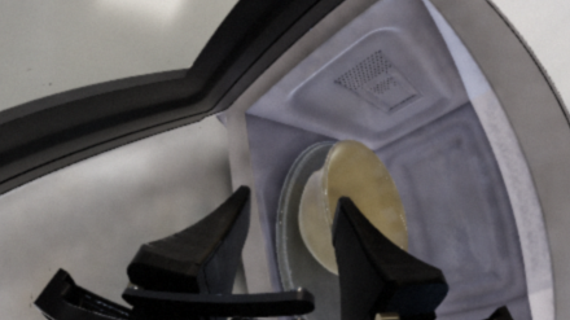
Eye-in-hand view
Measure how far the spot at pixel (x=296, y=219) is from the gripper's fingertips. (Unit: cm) 9 cm away.
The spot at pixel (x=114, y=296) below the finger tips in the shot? Yes.
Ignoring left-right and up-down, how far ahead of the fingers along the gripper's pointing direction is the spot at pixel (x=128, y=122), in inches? 1 in from the fingertips.
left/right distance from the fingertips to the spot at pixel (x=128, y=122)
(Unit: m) Should be 0.11 m left.
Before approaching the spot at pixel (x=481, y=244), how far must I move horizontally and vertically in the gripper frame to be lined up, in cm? The sideways and vertical offset from the gripper's axis to the spot at pixel (x=481, y=244) is 26 cm right and 14 cm down.
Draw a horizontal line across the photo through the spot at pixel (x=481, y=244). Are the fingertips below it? No.
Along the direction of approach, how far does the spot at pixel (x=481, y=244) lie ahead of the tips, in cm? 9 cm in the pointing direction.
